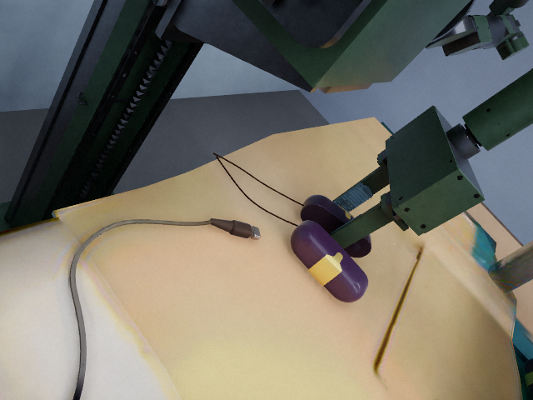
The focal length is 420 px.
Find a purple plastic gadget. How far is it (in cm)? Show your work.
Position in the image: (322, 249)
Endpoints: (295, 228), (361, 297)
Size in pixels = √((361 − 295)² + (297 − 228)²) = 95 px
True size ≈ 9.9 cm
Depth = focal length × true size / size in pixels = 420 × 9.9 / 95 = 43.8 cm
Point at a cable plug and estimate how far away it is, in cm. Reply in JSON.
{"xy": [255, 232], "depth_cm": 42.8}
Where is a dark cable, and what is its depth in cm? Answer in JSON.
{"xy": [74, 290], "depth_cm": 27.9}
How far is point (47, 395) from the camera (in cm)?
23.6
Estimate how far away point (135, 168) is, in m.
1.621
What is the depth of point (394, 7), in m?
0.348
